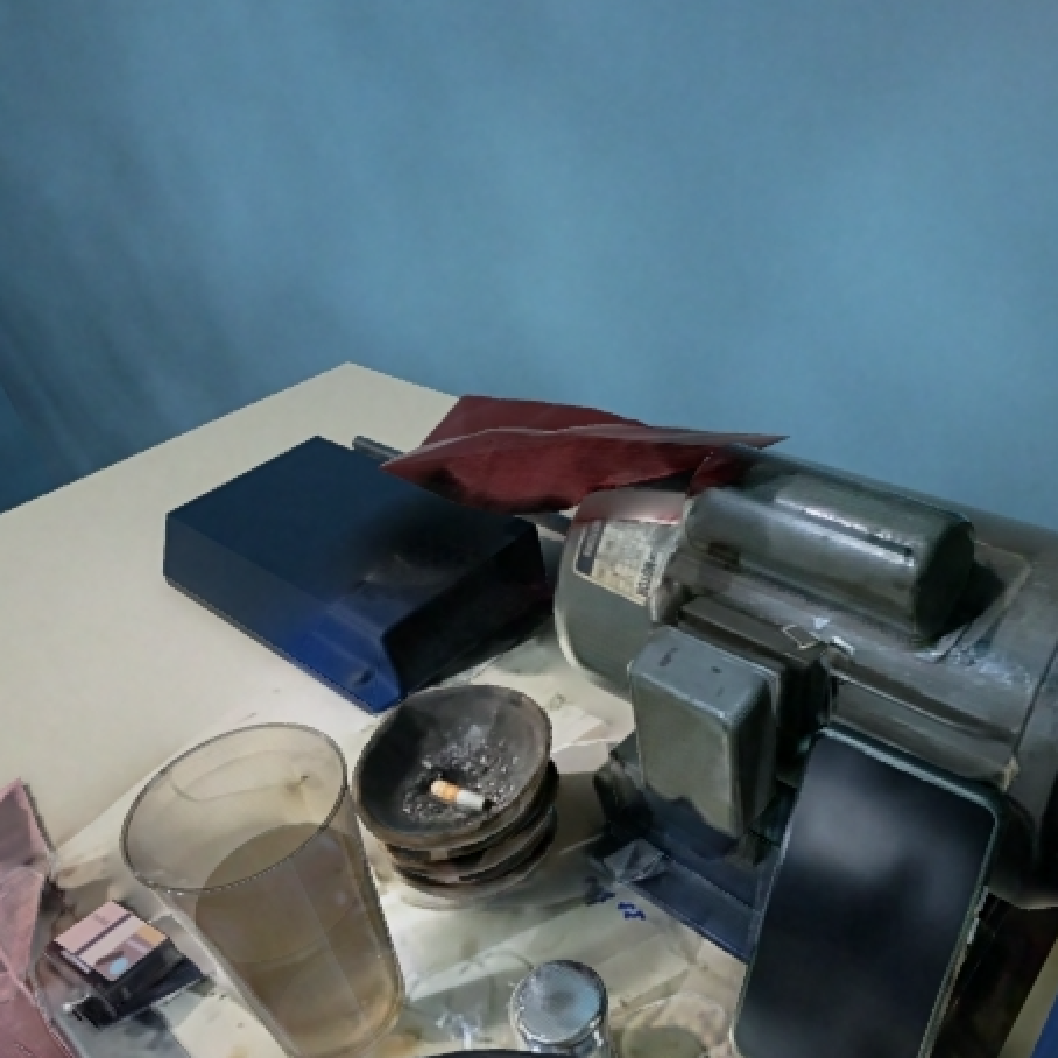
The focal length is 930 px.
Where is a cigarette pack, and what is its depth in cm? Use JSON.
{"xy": [89, 949], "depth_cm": 47.6}
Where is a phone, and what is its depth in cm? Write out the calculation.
Position in the image: (896, 844)
Opposite edges: (764, 908), (959, 968)
Size in the image = √((959 - 764)² + (968 - 908)²) = 204 px
Physical size ≈ 8.5 cm
Depth = focal length · physical size / size in the image = 930 · 8.5 / 204 = 38.8 cm
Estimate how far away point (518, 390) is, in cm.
105.0
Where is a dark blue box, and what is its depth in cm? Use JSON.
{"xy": [280, 546], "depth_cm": 70.4}
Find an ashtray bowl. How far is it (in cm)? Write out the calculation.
Position in the image: (441, 732)
Opposite edges: (354, 766), (545, 766)
Size in the image = 545 - 354 = 191 px
Physical size ≈ 10.0 cm
Depth = focal length · physical size / size in the image = 930 · 10.0 / 191 = 48.7 cm
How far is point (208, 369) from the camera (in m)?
1.543
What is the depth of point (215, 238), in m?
1.306
